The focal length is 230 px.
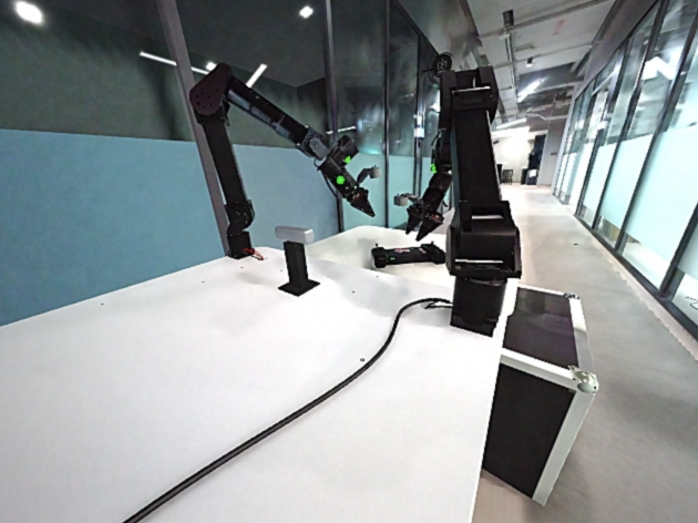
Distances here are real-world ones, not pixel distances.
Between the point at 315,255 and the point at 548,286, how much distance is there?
2092 mm

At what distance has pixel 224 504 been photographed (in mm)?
162

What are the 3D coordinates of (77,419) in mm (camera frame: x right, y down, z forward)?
(-263, 153, 229)

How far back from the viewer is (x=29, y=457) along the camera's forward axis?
199 millimetres

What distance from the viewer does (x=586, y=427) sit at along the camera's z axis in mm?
892

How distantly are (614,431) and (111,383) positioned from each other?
1491 millimetres

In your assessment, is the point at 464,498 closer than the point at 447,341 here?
Yes

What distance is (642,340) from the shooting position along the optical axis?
1291 mm

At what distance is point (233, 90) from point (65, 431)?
0.64 m

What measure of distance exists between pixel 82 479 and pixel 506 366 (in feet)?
2.57

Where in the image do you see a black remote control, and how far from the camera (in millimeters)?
(382,256), 673 millimeters

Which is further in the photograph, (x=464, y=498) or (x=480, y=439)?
(x=480, y=439)

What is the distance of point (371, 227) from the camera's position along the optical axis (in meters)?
1.20

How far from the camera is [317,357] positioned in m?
0.28

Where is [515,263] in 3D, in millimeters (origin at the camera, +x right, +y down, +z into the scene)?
(203, 2, 281)

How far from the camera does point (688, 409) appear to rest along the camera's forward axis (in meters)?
0.93

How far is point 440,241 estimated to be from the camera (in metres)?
0.92

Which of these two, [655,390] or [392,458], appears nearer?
[392,458]
